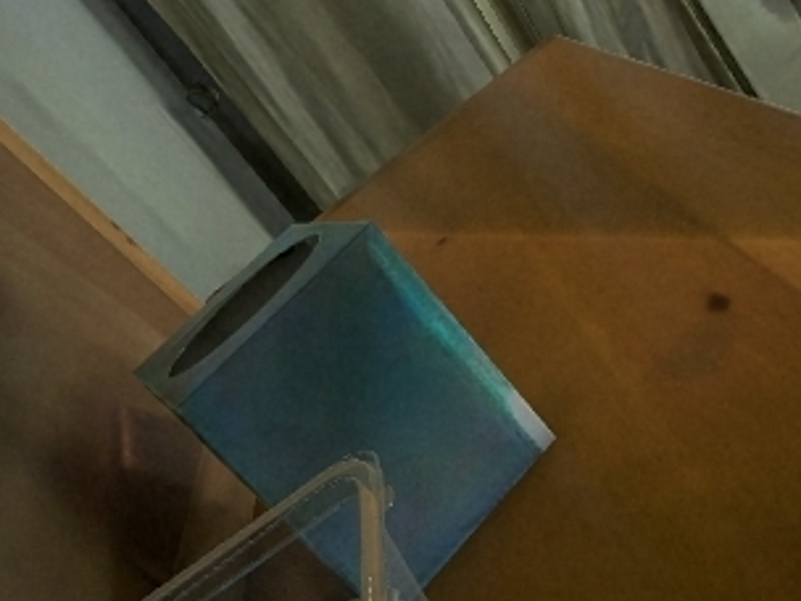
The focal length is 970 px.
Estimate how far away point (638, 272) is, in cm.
49.8
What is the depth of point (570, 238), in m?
0.59
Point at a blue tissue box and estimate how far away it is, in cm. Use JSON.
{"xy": [375, 330], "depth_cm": 39.2}
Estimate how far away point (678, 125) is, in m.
0.62
